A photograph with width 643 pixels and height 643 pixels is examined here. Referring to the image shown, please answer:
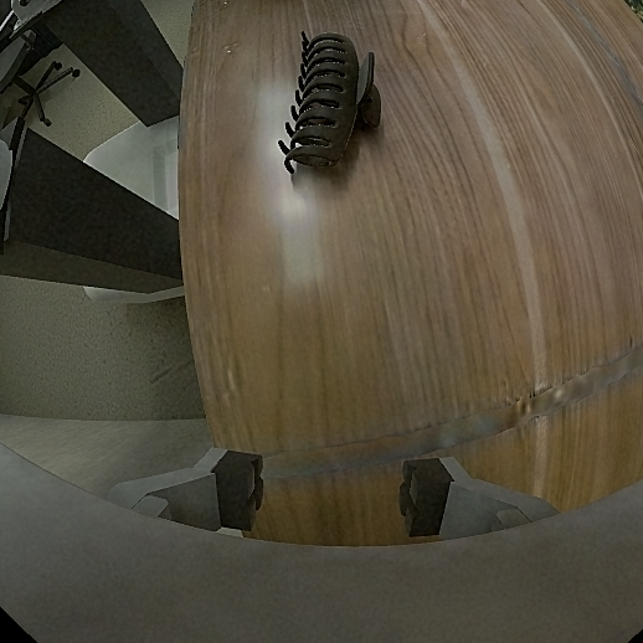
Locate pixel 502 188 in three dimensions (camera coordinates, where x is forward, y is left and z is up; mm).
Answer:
(172, -121, 88)

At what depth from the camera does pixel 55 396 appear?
1116 mm

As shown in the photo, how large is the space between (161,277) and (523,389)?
60.0 cm

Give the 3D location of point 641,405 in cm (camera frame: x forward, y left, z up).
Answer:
(16.8, -28.1, -8.4)

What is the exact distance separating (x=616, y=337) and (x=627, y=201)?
0.398ft

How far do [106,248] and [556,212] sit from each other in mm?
527

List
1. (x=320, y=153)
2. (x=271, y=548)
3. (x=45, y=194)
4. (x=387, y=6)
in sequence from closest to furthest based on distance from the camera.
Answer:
(x=271, y=548) → (x=320, y=153) → (x=387, y=6) → (x=45, y=194)

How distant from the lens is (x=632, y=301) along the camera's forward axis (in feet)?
0.55

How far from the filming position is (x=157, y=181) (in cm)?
70.5

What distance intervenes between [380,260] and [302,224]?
0.168 ft

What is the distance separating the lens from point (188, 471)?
0.07 meters

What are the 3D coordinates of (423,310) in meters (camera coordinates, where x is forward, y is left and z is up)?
(0.177, -0.060, 0.006)

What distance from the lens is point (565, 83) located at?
0.16 m

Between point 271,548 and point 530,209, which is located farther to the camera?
point 530,209

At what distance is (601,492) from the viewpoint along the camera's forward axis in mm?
172

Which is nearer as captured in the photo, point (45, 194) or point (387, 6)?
point (387, 6)

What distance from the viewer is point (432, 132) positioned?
0.570ft

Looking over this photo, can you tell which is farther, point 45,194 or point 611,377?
point 45,194

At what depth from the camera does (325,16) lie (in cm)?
17.4

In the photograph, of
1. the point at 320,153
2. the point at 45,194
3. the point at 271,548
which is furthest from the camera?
the point at 45,194

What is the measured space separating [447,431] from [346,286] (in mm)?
110

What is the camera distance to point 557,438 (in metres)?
0.17

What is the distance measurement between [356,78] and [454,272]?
13.5cm
